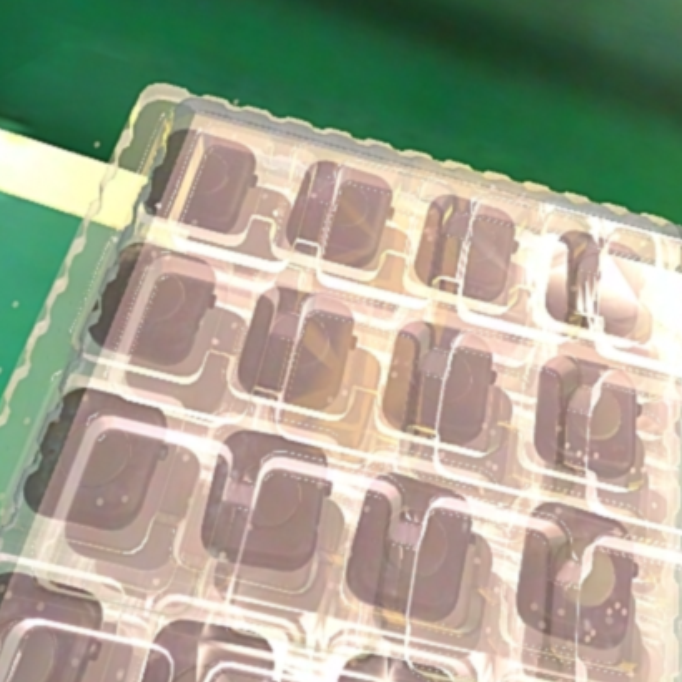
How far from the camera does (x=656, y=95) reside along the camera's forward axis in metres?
0.470

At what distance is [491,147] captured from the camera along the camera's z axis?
434mm

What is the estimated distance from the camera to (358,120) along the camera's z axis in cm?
42.7

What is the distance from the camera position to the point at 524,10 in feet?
1.588

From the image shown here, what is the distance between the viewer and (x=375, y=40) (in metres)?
0.454

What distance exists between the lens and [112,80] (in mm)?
414

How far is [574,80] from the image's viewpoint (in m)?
0.465
